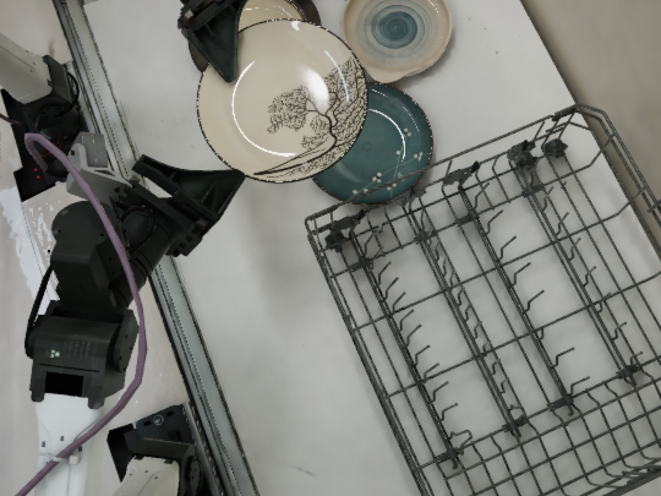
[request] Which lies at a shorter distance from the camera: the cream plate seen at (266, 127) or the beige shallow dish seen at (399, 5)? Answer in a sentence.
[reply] For the cream plate seen at (266, 127) versus the beige shallow dish seen at (399, 5), closer to the camera is the cream plate.
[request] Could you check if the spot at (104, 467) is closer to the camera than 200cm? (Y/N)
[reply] Y
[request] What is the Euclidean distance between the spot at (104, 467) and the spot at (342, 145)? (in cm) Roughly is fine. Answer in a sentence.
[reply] The Euclidean distance from the spot at (104, 467) to the spot at (342, 145) measures 60cm.
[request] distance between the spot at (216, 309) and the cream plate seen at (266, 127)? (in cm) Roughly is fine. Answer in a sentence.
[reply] In the real scene, the spot at (216, 309) and the cream plate seen at (266, 127) are separated by 36cm, point to point.
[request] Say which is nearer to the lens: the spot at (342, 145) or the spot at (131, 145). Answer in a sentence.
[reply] Of the two, the spot at (342, 145) and the spot at (131, 145), the one nearest the camera is the spot at (342, 145).
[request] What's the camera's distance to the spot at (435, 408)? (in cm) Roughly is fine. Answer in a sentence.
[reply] The distance between the lens and the spot at (435, 408) is 112cm.
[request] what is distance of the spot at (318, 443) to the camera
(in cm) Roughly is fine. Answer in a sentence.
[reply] Along the camera's viewing axis, the spot at (318, 443) is 115cm out.
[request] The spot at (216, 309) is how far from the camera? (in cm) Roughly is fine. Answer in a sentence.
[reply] By my estimate, the spot at (216, 309) is 121cm from the camera.
